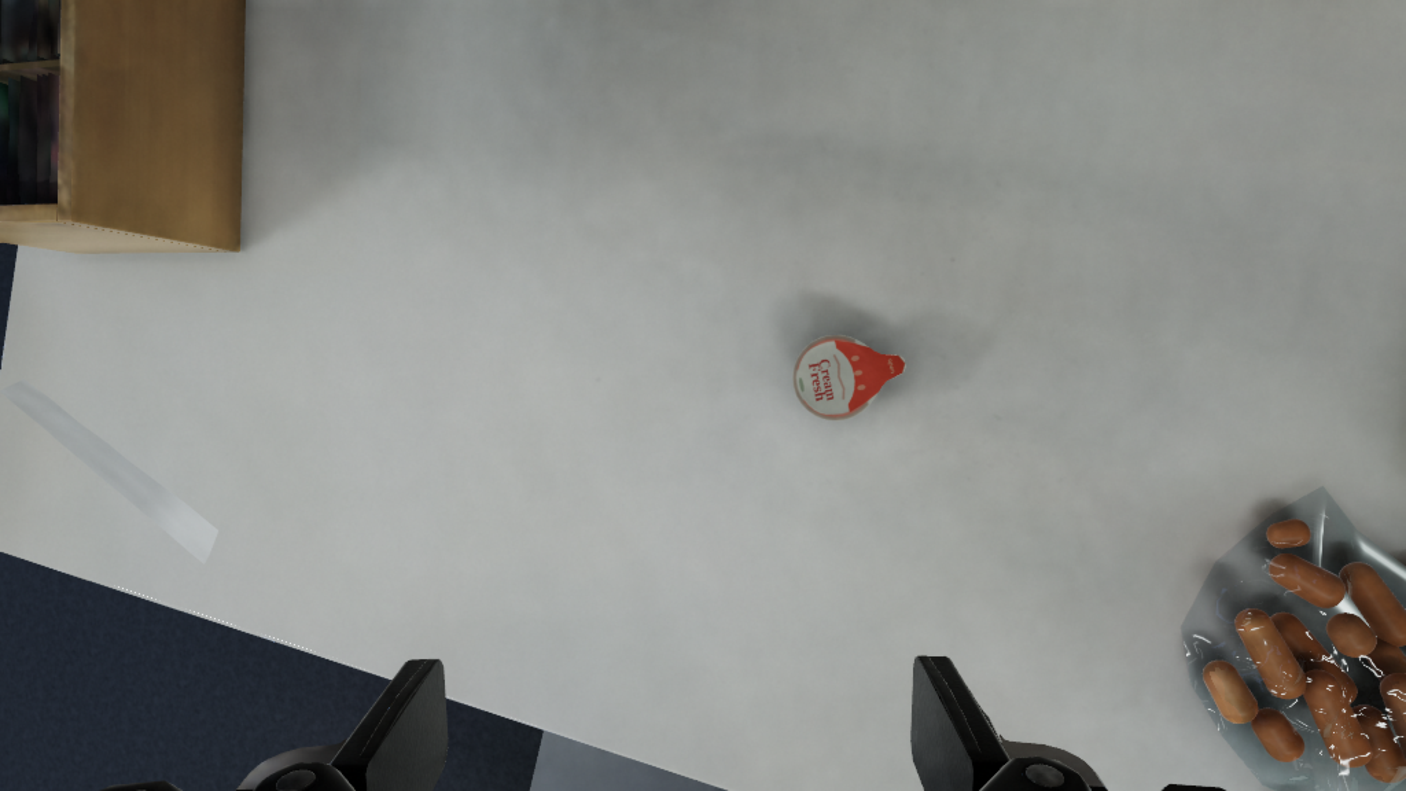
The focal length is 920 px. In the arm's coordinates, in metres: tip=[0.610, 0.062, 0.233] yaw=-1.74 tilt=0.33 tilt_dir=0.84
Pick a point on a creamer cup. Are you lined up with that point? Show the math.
Creamer cup: pixel (823, 389)
Going straight down, the gripper lands at: (838, 513)
Offset right in the picture ≈ -0.002 m
Offset up in the picture ≈ 0.054 m
Picture right, in the arm's axes = (cos(yaw), sin(yaw)) = (cos(-1.74), sin(-1.74)) = (-0.168, -0.986)
Picture up, in the arm's axes = (-sin(yaw), cos(yaw)) = (0.986, -0.168)
Move = offset right × picture right + offset up × picture up = -0.002 × (-0.168, -0.986) + 0.054 × (0.986, -0.168) = (0.054, -0.007) m
Target = tip + move = (0.610, 0.062) + (0.054, -0.007) = (0.664, 0.055) m
Distance to move = √(0.054² + (-0.007)²) = 0.054 m
Lined up (within 0.02 m)? 0.054 ≥ 0.02, so no
